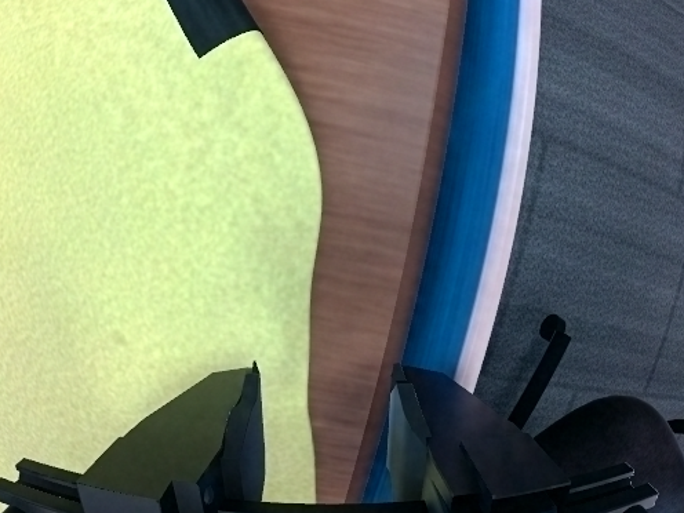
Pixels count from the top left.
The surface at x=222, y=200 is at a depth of 3.8 in.
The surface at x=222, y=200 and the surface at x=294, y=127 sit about 1.0 in from each other.
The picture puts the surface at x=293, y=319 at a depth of 4.0 in.
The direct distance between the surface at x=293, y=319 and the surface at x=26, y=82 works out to 4.1 in.
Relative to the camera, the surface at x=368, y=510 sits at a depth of 1.9 in.
